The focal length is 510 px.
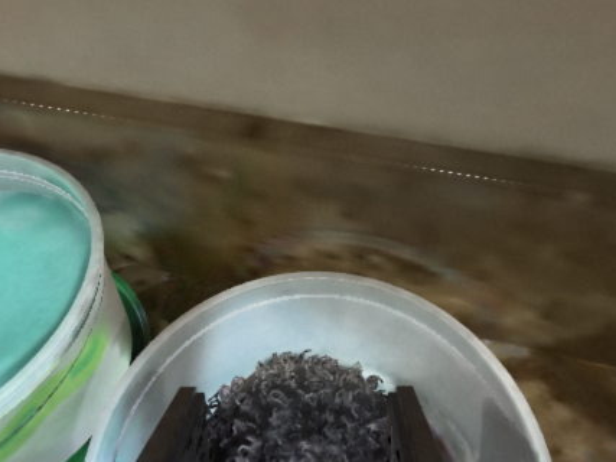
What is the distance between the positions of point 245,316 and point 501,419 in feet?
0.268

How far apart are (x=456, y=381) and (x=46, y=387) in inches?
4.65

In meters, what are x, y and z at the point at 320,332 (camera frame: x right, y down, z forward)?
(0.005, 0.036, 0.179)

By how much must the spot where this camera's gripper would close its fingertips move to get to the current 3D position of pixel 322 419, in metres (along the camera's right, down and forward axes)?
(0.007, 0.005, 0.021)

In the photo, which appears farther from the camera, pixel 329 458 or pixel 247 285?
pixel 247 285

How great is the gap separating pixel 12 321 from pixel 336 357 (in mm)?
109

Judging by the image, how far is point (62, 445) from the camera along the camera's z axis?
165mm

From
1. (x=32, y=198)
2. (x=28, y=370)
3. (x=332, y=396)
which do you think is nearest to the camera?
(x=28, y=370)

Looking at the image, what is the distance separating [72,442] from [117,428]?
0.047 meters

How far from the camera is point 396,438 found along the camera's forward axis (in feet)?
0.347

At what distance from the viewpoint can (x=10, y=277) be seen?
17.6 cm

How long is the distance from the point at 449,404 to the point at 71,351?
0.382ft

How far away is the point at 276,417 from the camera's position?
143 mm

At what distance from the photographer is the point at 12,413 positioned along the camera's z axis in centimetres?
13.3

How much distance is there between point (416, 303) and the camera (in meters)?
0.152

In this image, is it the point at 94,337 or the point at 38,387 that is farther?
the point at 94,337

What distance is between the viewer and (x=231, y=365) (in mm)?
176

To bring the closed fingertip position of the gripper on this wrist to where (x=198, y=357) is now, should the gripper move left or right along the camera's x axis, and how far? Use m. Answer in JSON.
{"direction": "left", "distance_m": 0.032}

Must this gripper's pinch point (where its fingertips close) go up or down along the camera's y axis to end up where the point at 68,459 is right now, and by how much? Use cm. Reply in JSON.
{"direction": "down", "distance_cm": 2.9}

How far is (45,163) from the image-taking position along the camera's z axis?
17.6cm

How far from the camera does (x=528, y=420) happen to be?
0.128m

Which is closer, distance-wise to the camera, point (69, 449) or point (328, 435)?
point (328, 435)

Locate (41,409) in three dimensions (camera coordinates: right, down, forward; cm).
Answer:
(-7.4, 4.9, 14.3)

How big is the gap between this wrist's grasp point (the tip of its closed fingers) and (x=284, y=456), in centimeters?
1.9

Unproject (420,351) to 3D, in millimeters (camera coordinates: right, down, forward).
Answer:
(37, 39, 164)

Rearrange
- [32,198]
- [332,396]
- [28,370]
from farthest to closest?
[32,198] > [332,396] > [28,370]

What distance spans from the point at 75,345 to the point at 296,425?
2.60 inches
